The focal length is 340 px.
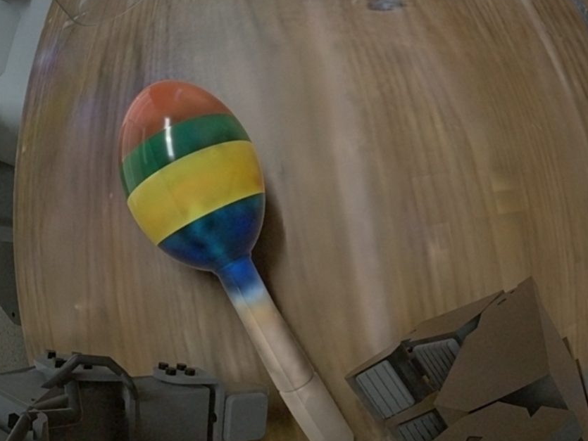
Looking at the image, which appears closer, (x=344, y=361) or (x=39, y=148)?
(x=344, y=361)

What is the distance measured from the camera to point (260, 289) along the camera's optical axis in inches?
5.17

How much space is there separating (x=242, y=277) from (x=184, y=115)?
6.4 cm

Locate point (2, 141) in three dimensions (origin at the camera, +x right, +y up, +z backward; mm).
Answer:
(-460, 132, -380)

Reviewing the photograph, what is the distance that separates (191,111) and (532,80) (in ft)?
0.691

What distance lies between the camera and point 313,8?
179mm

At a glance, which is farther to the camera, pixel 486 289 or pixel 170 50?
pixel 170 50

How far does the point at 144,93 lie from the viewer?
0.118 m

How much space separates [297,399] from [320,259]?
0.066m

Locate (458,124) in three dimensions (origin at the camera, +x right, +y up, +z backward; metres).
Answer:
(0.091, 0.055, -0.167)

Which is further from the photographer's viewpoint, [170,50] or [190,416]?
[170,50]

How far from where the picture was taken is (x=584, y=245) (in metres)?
0.155

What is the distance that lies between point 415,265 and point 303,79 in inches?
4.49

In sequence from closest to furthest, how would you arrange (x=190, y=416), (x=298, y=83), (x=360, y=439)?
(x=190, y=416) < (x=360, y=439) < (x=298, y=83)

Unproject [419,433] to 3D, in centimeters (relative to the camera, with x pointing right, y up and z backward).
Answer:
(4.8, -8.3, -10.6)

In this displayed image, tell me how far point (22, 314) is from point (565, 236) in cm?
33.8

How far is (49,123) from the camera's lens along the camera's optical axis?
17.4 centimetres

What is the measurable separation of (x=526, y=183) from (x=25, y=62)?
2.142ft

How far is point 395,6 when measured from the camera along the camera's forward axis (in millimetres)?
179

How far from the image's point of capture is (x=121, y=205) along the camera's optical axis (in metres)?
0.164

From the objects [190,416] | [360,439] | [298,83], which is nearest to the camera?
[190,416]

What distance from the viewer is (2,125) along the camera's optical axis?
359 mm

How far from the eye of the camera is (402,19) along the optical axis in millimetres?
178
